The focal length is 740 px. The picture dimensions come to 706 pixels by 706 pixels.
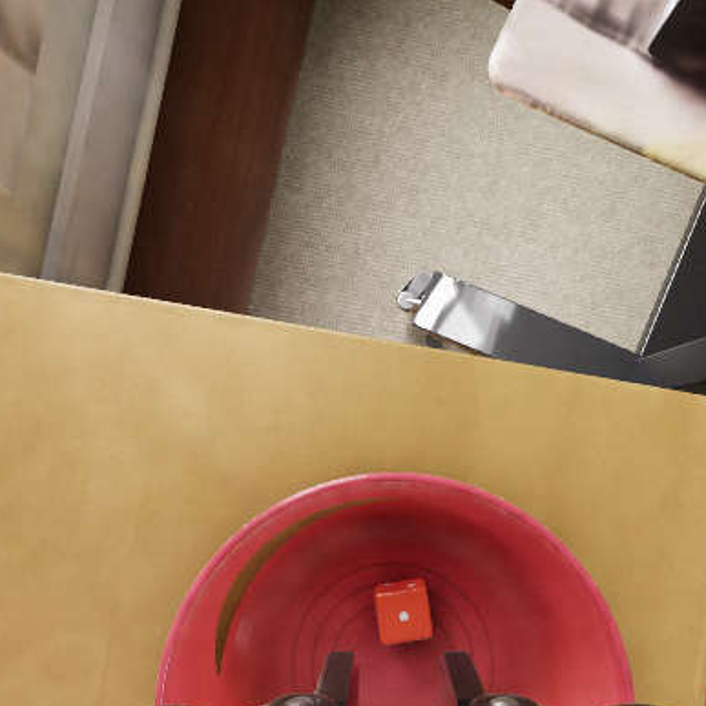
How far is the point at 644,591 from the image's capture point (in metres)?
0.226

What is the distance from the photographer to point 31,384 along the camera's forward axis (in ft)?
0.795

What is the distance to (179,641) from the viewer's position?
0.608 ft

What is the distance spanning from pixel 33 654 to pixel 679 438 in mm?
216

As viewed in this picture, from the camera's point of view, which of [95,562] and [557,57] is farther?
[557,57]

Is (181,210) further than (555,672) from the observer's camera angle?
Yes

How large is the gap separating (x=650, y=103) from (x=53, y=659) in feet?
0.929

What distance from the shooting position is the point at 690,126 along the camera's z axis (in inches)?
10.98

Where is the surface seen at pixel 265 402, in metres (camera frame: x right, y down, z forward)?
(-0.028, 0.016, 0.239)

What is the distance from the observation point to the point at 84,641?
23.1 centimetres

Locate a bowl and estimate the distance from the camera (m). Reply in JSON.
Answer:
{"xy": [249, 571], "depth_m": 0.213}

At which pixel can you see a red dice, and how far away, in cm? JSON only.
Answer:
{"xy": [398, 621], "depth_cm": 20.7}

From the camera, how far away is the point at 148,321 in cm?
24.3

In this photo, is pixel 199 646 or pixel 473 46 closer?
pixel 199 646

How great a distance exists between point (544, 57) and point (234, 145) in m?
0.806

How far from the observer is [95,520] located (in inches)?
9.28

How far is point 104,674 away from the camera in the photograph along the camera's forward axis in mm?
229

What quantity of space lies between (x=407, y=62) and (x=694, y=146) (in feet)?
2.680

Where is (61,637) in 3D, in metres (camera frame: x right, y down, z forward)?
(-0.092, 0.090, 0.231)
